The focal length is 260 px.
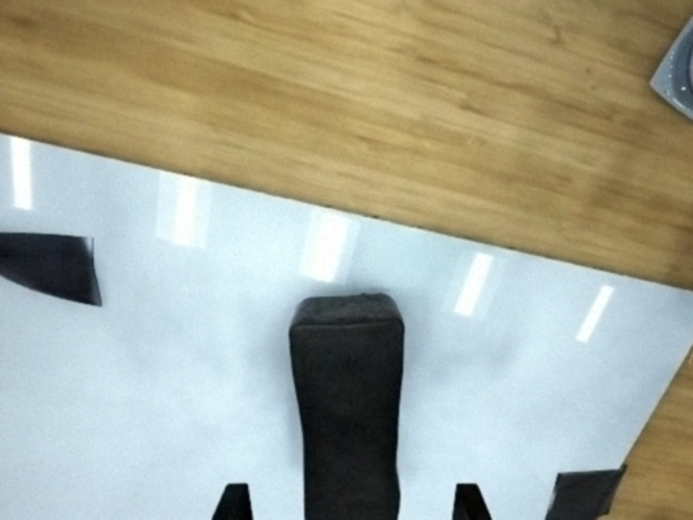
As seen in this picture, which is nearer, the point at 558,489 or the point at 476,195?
the point at 476,195

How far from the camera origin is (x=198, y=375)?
0.489 ft

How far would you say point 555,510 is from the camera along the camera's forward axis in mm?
167

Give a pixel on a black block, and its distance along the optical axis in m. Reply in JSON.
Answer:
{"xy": [360, 416], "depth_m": 0.118}

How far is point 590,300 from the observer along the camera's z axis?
131 millimetres

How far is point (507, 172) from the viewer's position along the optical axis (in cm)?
12.2

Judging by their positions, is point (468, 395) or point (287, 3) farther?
point (468, 395)

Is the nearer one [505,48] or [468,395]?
[505,48]

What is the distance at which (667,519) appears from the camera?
0.568 ft

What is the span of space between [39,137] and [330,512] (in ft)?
0.745

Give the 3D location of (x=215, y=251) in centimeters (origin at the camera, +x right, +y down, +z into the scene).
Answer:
(-6.4, -0.4, 13.1)

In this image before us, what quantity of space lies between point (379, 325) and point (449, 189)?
0.243 feet

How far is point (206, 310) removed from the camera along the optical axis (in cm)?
13.9

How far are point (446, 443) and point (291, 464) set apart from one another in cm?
9.6

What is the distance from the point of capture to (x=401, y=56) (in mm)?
112

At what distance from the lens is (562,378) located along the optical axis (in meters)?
0.143

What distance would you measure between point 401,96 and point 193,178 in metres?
0.102

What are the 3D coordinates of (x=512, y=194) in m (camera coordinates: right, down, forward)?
(0.083, -0.032, 0.124)
